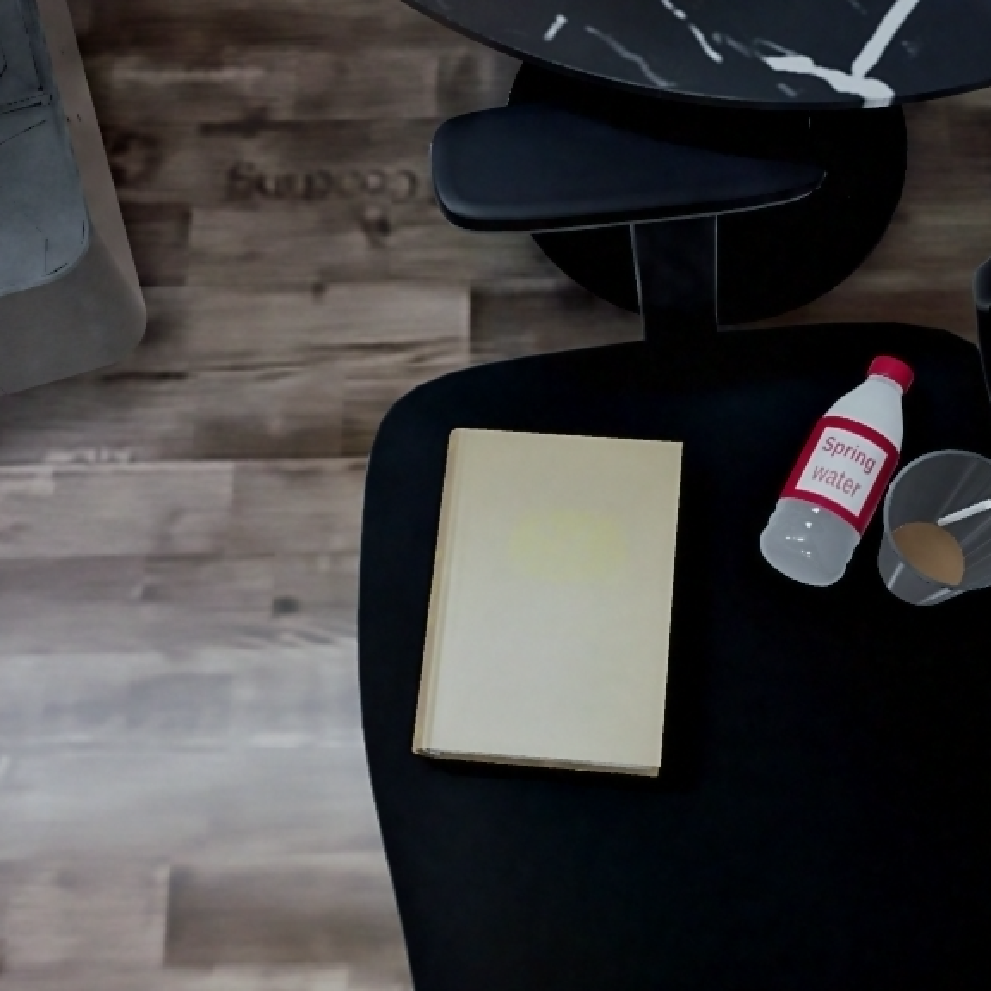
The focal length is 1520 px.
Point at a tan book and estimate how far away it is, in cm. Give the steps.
Position in the image: (535, 522)
Edge pixels: (535, 767), (561, 435)
Apparent size = sqrt((561 - 535)^2 + (767 - 435)^2) = 333 px
True size: about 22.7 cm
Distance = focal length * true size / apparent size = 1520 * 22.7 / 333 = 103.6 cm
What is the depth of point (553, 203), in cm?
91.5
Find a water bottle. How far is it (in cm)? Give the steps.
Position in the image: (847, 503)
Edge pixels: (790, 577), (889, 378)
Apparent size = sqrt((889 - 790)^2 + (577 - 378)^2) = 222 px
True size: about 15.8 cm
Distance = focal length * true size / apparent size = 1520 * 15.8 / 222 = 108.2 cm
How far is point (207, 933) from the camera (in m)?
1.417
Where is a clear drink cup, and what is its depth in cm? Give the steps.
Position in the image: (966, 544)
Edge pixels: (925, 454), (971, 589)
Apparent size = sqrt((971 - 925)^2 + (589 - 454)^2) = 143 px
True size: about 9.3 cm
Distance = focal length * true size / apparent size = 1520 * 9.3 / 143 = 98.9 cm
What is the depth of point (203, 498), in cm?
155.1
